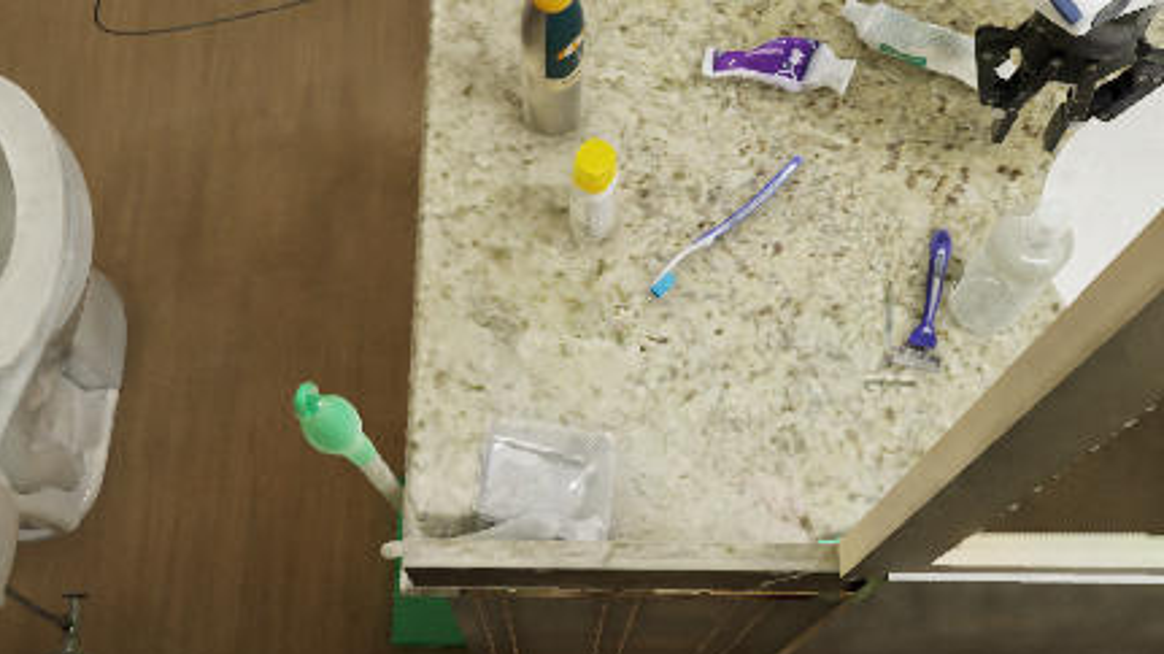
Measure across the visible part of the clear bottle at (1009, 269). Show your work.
Actual size ~ 5.6 cm
Edge pixels: (980, 244), (1038, 294)
Size in the image = sqrt((1038 - 980)**2 + (294 - 244)**2) = 77 px
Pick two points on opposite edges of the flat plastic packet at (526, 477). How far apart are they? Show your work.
Actual size ~ 10.8 cm
Edge pixels: (478, 470), (612, 490)
Size in the image = sqrt((612 - 478)**2 + (490 - 470)**2) = 135 px
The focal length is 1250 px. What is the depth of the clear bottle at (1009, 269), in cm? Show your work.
Distance from the camera = focal length * actual size / size in the image = 1250 * 5.6 / 77 = 90.9 cm
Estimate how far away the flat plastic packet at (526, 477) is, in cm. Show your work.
Distance from the camera = focal length * actual size / size in the image = 1250 * 10.8 / 135 = 100.0 cm
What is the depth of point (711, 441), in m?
1.010
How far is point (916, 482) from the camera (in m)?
0.702
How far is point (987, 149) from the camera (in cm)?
108.2
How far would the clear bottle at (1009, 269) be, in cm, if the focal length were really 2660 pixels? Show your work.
Distance from the camera = focal length * actual size / size in the image = 2660 * 5.6 / 77 = 193.5 cm
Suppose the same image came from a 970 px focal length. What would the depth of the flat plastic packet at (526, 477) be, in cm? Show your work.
Distance from the camera = focal length * actual size / size in the image = 970 * 10.8 / 135 = 77.6 cm
